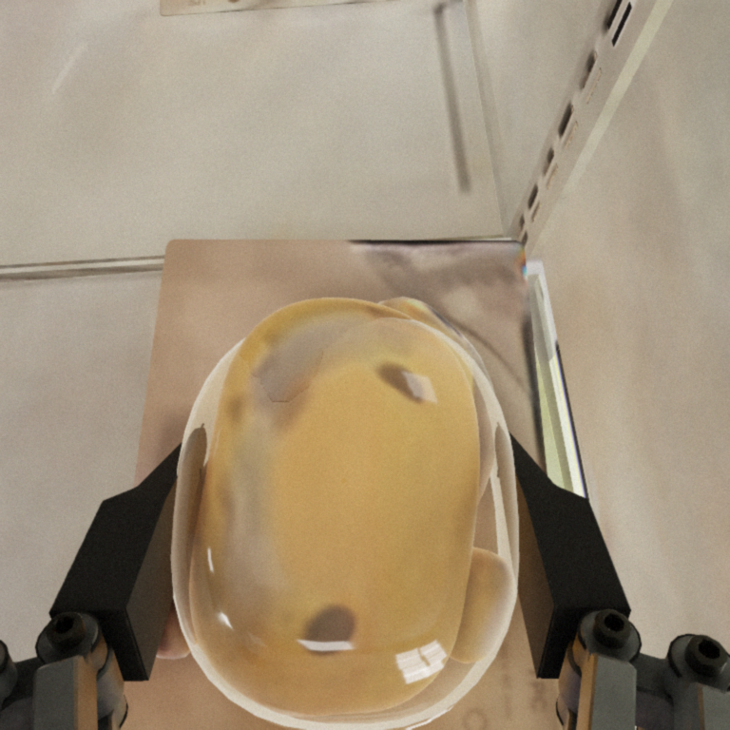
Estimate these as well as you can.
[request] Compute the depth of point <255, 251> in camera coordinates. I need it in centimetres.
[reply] 22.3 centimetres
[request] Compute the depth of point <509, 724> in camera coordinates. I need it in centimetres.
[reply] 17.0 centimetres
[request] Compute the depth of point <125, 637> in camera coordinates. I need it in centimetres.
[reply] 11.0 centimetres
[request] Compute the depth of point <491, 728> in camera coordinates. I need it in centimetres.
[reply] 16.9 centimetres
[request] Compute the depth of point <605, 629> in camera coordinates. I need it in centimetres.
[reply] 9.9 centimetres
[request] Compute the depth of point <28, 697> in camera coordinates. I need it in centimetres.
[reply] 10.0 centimetres
